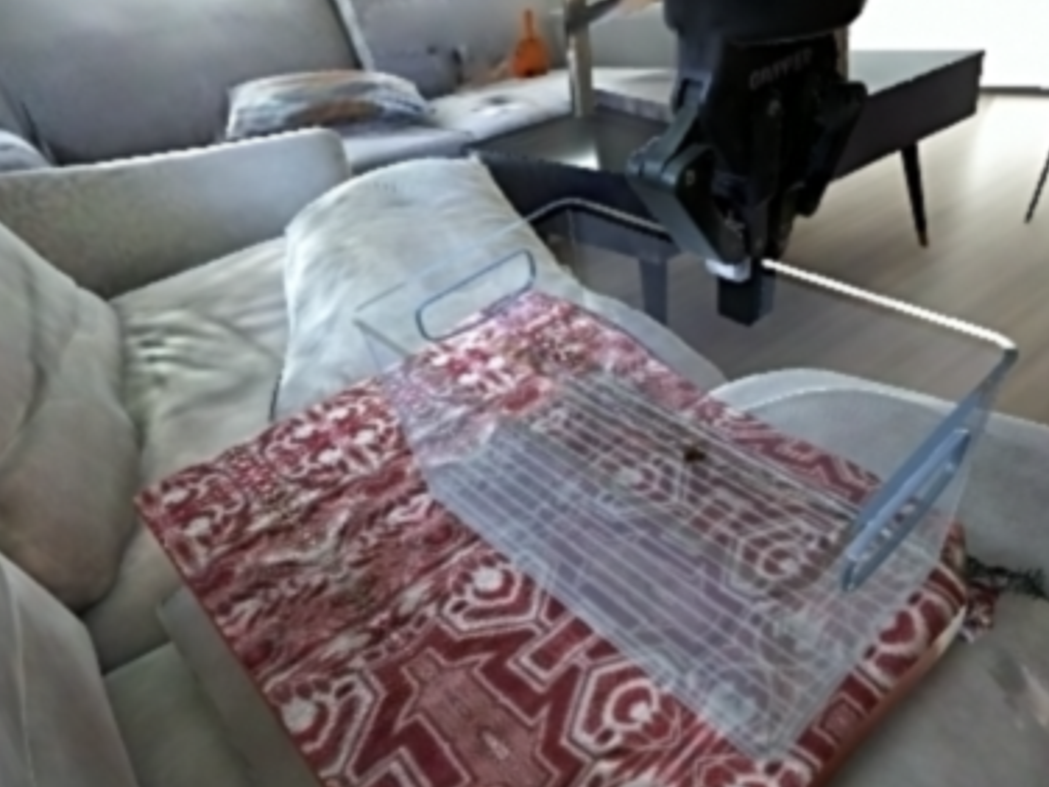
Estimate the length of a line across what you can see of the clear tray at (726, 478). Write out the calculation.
Actual span ≈ 27.8 cm
Edge pixels: (488, 237), (922, 585)
Apparent span = √((922 - 488)² + (585 - 237)²) = 556 px
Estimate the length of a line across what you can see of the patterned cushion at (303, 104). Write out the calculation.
Actual span ≈ 45.9 cm
Edge pixels: (231, 107), (426, 101)
Apparent span = √((426 - 231)² + (107 - 101)²) = 195 px
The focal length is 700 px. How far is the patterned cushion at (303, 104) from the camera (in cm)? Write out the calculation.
Distance from the camera = focal length × actual span / apparent span = 700 × 45.9 / 195 = 164.8 cm
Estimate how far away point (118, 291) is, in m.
1.18
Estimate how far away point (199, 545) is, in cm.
38.4
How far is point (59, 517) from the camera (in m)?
0.53
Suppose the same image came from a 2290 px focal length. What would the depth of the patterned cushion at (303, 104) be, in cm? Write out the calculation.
Distance from the camera = focal length × actual span / apparent span = 2290 × 45.9 / 195 = 539.0 cm
